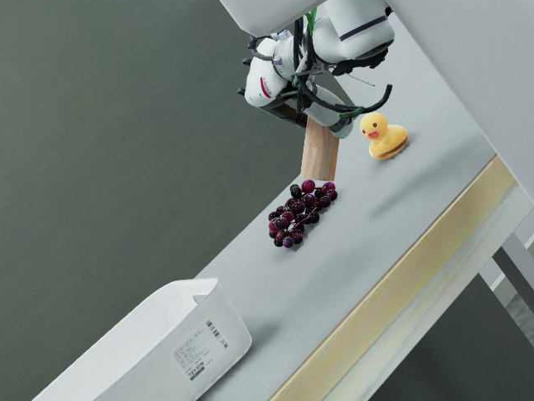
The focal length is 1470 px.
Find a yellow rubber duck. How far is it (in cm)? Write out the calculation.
Pixel: (374, 123)
Edges: (375, 112), (393, 155)
Size in pixels = √((393 − 375)² + (155 − 112)²) = 47 px
Actual size ≈ 6.8 cm
Distance = focal length × actual size / size in pixels = 1470 × 6.8 / 47 = 212.7 cm
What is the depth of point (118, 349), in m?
1.957
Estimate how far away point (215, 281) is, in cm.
183.5
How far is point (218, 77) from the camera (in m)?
2.636
